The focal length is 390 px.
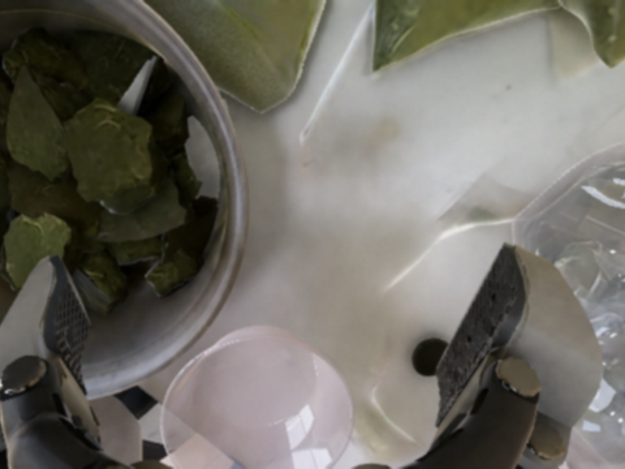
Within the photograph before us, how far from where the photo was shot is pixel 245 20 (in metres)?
0.245

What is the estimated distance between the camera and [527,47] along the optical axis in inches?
13.48

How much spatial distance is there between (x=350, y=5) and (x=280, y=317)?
274mm

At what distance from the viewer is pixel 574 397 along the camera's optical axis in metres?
0.081

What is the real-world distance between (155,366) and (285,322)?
16.3cm

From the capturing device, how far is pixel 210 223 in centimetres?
32.6

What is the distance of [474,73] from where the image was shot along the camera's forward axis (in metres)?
0.342

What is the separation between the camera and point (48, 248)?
0.251m

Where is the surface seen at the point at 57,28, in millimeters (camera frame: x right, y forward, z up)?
(-174, 264, 141)

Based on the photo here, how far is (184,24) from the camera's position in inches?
9.60

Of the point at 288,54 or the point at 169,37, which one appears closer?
the point at 169,37

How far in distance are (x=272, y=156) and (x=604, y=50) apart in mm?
240

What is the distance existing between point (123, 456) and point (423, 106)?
453 mm

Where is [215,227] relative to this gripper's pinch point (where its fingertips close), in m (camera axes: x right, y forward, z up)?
(-0.071, 0.196, 0.008)

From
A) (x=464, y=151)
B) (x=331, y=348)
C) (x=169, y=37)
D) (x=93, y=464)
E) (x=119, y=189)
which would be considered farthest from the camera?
(x=331, y=348)

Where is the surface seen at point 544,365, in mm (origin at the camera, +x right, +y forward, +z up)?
(47, 81, -26)

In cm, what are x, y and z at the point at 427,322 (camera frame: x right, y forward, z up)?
(11.5, 39.9, -8.8)

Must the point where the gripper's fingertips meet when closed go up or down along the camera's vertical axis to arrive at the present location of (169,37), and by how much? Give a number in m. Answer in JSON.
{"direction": "up", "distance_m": 0.096}

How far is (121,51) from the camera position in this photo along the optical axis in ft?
0.869

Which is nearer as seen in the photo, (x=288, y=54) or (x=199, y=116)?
(x=288, y=54)

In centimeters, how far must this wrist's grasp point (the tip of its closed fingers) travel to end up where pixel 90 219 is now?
19.0

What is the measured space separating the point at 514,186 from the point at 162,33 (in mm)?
325

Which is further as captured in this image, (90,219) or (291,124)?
(291,124)

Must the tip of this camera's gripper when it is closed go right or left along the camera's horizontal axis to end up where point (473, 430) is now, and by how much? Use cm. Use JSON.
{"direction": "right", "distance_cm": 3.8}

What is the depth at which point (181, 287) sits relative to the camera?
308mm

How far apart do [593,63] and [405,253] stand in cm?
23.1

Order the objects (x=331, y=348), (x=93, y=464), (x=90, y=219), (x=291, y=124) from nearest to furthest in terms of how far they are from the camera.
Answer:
(x=93, y=464) < (x=90, y=219) < (x=291, y=124) < (x=331, y=348)
